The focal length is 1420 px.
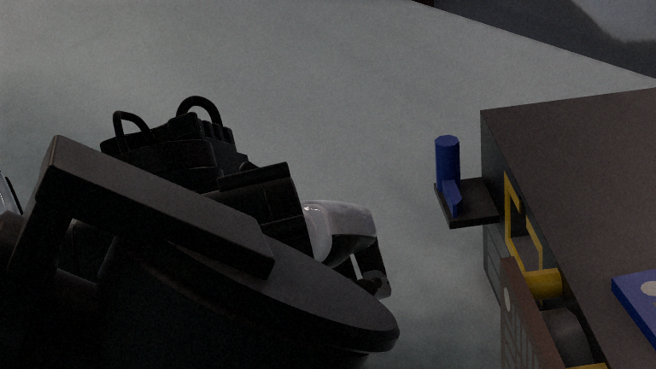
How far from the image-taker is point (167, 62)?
51.17 inches

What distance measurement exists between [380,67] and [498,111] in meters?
0.36

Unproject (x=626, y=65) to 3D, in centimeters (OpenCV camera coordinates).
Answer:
(27.5, -11.0, 130.4)

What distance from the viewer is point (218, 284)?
36.5 centimetres

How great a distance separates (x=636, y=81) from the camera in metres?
1.20

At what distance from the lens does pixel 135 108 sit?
4.018 feet

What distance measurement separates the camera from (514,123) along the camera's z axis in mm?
888

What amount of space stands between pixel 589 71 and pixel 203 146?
659 millimetres

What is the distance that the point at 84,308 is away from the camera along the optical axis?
1.277 feet

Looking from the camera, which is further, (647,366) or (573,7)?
(573,7)

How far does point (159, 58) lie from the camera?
130.9cm

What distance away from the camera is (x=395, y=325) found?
1.328 ft

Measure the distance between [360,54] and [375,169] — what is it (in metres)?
0.21

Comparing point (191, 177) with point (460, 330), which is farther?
point (460, 330)

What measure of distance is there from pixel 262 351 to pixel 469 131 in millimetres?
788

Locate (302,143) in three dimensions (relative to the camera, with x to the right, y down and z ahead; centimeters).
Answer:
(-2.0, -3.4, 114.8)

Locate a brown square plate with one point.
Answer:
[517,313]

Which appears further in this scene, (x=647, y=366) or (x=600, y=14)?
(x=600, y=14)
